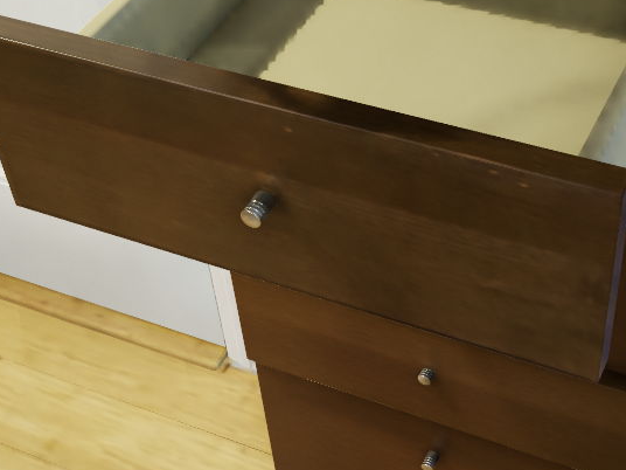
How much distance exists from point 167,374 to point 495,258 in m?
1.378

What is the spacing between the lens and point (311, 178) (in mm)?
582

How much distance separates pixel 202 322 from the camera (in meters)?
1.877

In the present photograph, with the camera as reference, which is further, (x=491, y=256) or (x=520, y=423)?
(x=520, y=423)

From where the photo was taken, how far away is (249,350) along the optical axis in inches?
41.87

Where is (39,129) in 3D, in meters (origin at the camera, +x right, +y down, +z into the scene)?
(-0.146, -0.056, 0.656)

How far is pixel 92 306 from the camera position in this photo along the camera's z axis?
6.514 feet

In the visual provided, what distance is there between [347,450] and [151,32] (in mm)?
525

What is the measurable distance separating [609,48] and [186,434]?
118.9 centimetres

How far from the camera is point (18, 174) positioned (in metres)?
0.694

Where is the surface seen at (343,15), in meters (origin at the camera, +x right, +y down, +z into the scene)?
(0.020, -0.142, 0.795)

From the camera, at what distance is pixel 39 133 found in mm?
659

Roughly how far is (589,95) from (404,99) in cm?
10.9

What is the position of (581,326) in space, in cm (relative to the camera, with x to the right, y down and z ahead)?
(12.6, 4.3, 56.3)

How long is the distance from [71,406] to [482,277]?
4.539ft

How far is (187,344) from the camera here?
6.259ft

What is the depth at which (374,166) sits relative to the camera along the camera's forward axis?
556 mm

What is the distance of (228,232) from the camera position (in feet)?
2.099

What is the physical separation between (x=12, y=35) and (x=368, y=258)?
21.1cm
